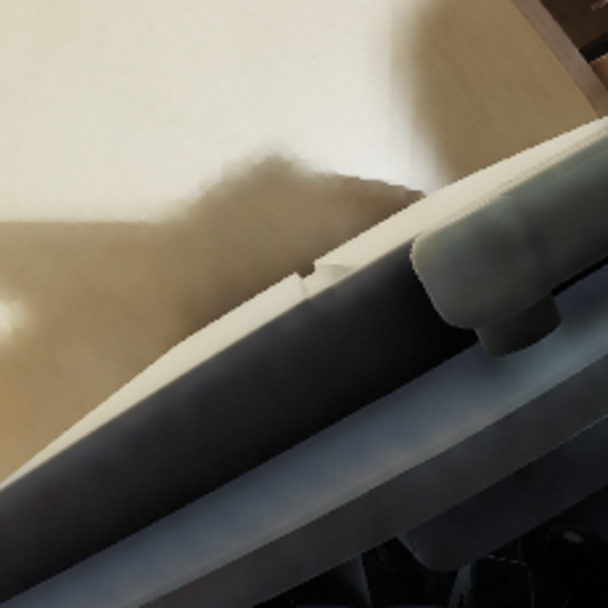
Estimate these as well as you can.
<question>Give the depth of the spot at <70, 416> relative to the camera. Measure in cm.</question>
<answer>Close to 38 centimetres.</answer>
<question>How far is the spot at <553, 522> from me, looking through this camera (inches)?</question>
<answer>Looks like 8 inches.</answer>
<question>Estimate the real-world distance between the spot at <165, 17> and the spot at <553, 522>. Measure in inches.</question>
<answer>13 inches or so.</answer>
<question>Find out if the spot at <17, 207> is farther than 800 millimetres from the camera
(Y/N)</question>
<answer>N</answer>
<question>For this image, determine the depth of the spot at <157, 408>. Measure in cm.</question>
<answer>Somewhere near 3 centimetres.</answer>
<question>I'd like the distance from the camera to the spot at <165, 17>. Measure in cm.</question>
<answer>36 centimetres from the camera.</answer>
